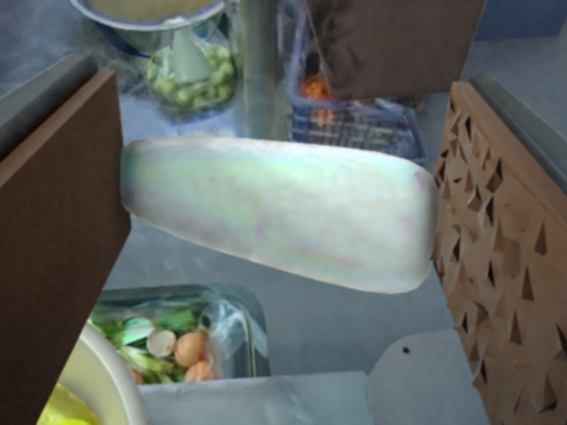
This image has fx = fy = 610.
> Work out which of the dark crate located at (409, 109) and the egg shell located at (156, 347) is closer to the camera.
The egg shell
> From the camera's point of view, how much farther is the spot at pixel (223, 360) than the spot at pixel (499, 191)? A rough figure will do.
Around 74 centimeters
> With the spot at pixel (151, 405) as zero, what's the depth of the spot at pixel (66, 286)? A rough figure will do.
Around -37 centimeters
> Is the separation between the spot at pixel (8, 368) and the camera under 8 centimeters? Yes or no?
Yes
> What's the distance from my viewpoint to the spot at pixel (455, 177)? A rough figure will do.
Around 8 centimeters
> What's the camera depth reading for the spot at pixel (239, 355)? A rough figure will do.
Around 80 centimeters
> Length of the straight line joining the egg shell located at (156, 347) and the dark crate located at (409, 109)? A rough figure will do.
Around 104 centimeters
